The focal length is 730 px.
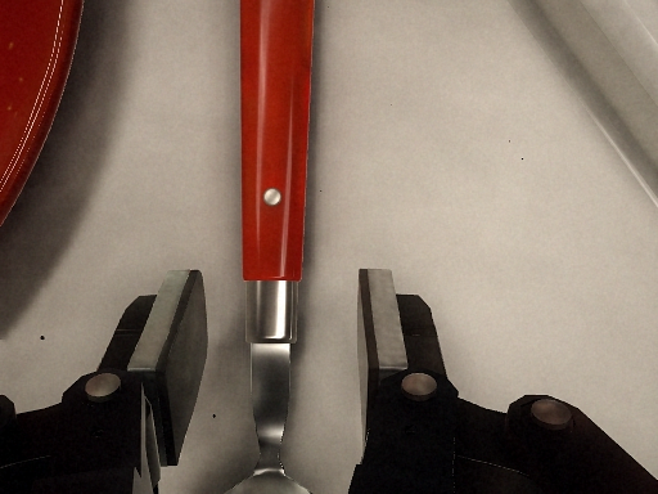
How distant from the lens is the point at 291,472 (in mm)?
177

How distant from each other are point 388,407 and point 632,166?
0.111 meters

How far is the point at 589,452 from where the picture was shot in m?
0.099

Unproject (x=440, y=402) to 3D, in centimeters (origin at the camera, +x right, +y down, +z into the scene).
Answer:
(1.7, 2.3, 10.9)

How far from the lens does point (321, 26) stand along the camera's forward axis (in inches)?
7.33

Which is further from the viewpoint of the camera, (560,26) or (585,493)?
(560,26)

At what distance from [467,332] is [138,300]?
8.1 cm

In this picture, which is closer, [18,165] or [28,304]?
[18,165]

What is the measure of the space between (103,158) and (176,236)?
0.088ft

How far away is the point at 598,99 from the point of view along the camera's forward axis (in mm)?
184

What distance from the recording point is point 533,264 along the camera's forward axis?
182 mm

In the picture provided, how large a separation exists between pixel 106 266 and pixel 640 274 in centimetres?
13.3

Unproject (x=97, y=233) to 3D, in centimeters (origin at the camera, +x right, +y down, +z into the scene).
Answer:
(-5.8, -0.3, 18.1)

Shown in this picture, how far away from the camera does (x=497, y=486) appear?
4.16 inches

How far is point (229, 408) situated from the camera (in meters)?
0.178

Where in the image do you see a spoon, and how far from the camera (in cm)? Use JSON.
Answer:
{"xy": [275, 264], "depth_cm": 17.0}

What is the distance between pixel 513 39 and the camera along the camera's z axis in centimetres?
18.7
